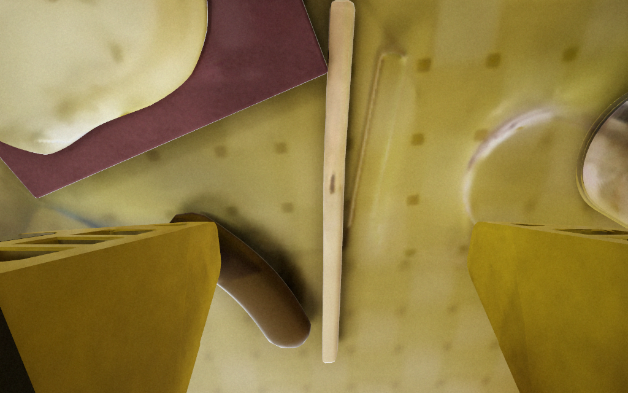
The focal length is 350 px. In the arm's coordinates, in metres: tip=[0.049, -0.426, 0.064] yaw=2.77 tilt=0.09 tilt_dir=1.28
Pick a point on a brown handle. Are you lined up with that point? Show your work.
Brown handle: at (277, 309)
Spot straight below the gripper: (338, 200)
Error right in the image: about -0.021 m
Error up in the image: about -0.045 m
Image right, in the arm's axes = (cos(yaw), sin(yaw)) = (cos(2.77), sin(2.77)) = (-0.932, 0.363)
Image up, in the arm's axes = (-sin(yaw), cos(yaw)) = (-0.363, -0.932)
Move = error right * image right + error up * image up = -0.021 * (-0.932, 0.363) + (-0.045) * (-0.363, -0.932) = (0.036, 0.034) m
Goal = tip + move = (0.049, -0.426) + (0.036, 0.034) = (0.085, -0.392) m
Distance to move = sqrt(0.036^2 + 0.034^2) = 0.050 m
Lined up (within 0.02 m)? 0.050 >= 0.02, so no
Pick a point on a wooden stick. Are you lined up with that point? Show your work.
Wooden stick: at (339, 83)
Spot straight below the gripper: (338, 200)
Error right in the image: about -0.001 m
Error up in the image: about 0.037 m
Image right, in the arm's axes = (cos(yaw), sin(yaw)) = (cos(2.77), sin(2.77)) = (-0.932, 0.363)
Image up, in the arm's axes = (-sin(yaw), cos(yaw)) = (-0.363, -0.932)
Move = error right * image right + error up * image up = -0.001 * (-0.932, 0.363) + 0.037 * (-0.363, -0.932) = (-0.012, -0.035) m
Goal = tip + move = (0.049, -0.426) + (-0.012, -0.035) = (0.037, -0.461) m
Distance to move = sqrt((-0.012)^2 + (-0.035)^2) = 0.037 m
Lined up (within 0.02 m)? 0.037 >= 0.02, so no
